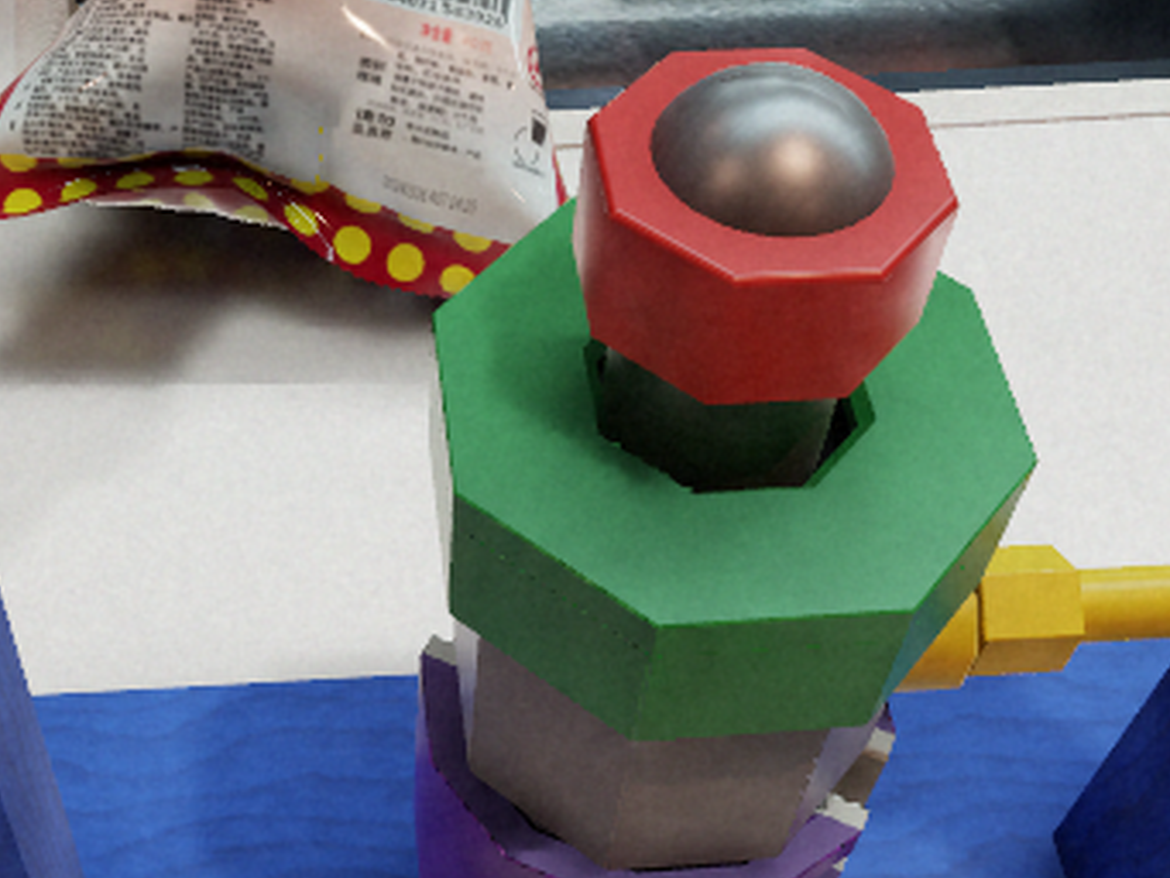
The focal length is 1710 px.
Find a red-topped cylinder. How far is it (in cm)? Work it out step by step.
Location: (746, 341)
Opposite edges: (580, 277), (940, 261)
Size in the image = sqrt((940 - 580)^2 + (277 - 261)^2) = 360 px
Actual size: about 3.4 cm
Depth = focal length * actual size / size in the image = 1710 * 3.4 / 360 = 16.1 cm
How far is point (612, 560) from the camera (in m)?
0.170
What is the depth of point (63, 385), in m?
0.386
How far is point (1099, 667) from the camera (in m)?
0.337
